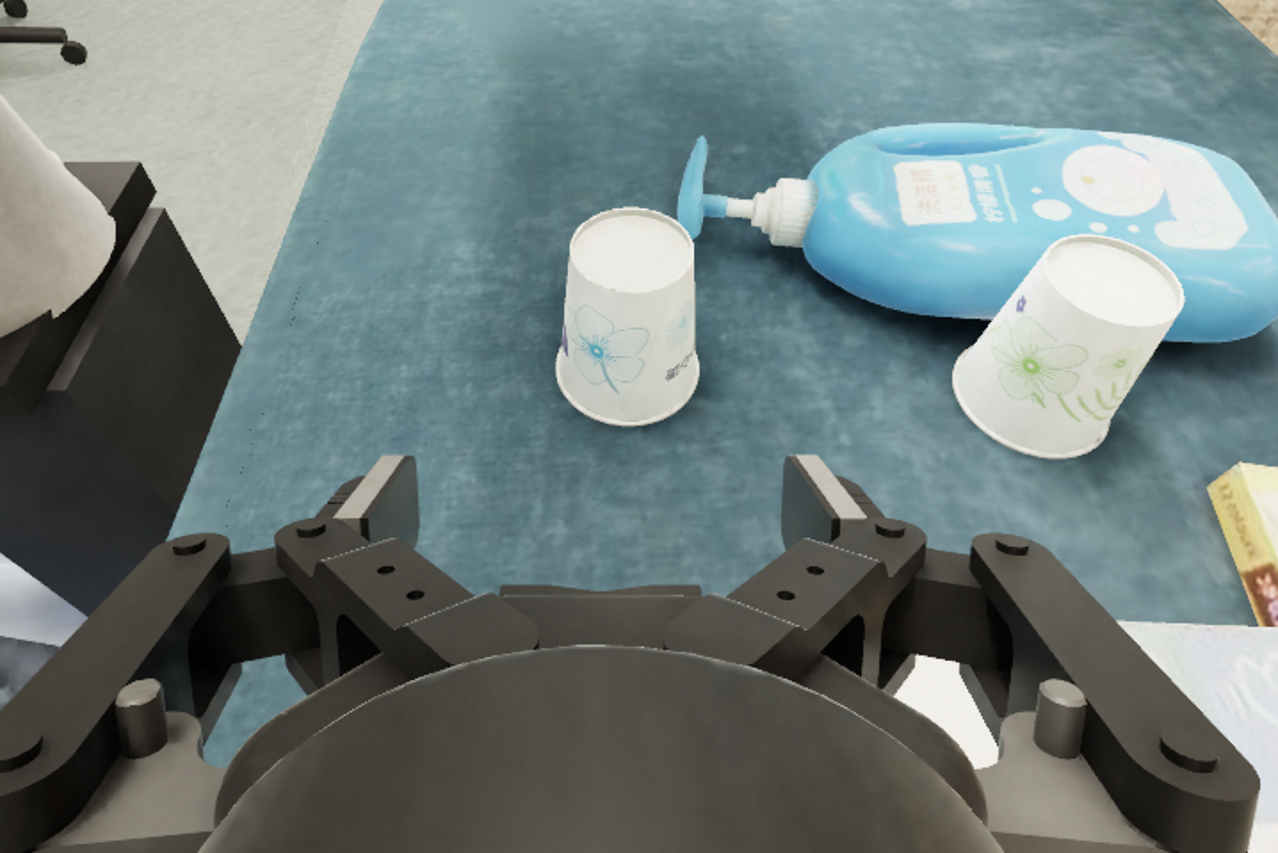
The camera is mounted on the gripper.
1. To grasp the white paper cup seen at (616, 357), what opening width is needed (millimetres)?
About 58 mm
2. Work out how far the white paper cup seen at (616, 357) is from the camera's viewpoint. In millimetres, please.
About 337 mm
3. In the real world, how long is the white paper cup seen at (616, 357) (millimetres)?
About 101 mm
